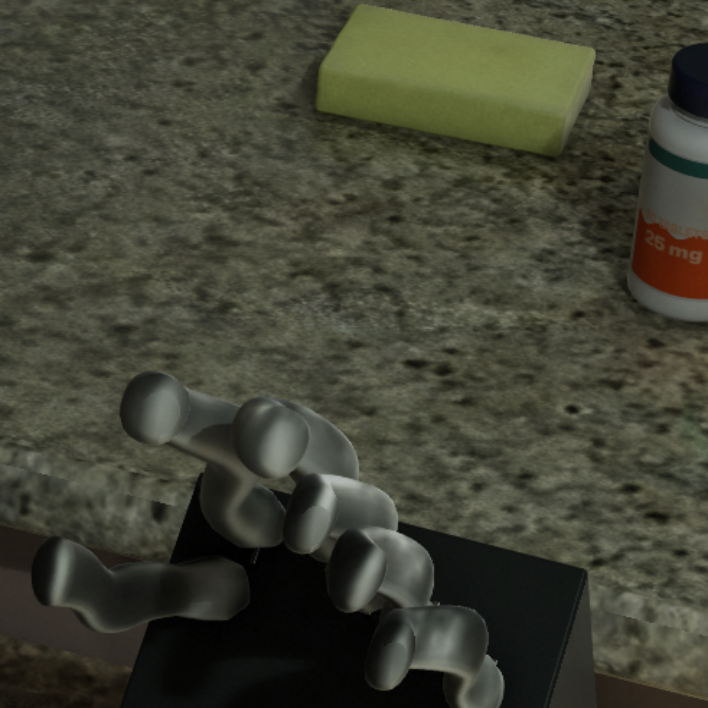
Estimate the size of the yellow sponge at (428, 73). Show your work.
Physical size ≈ 11.6 cm
Edges: (326, 54), (583, 104)
Size in the image = √((583 - 326)² + (104 - 54)²) = 262 px
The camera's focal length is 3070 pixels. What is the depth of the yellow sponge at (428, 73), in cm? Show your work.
Distance = focal length × physical size / size in the image = 3070 × 11.6 / 262 = 135.9 cm
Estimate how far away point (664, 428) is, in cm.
117.9
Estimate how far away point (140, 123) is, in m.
1.341
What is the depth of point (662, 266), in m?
1.231
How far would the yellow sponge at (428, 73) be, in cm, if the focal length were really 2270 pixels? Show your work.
Distance = focal length × physical size / size in the image = 2270 × 11.6 / 262 = 100.5 cm
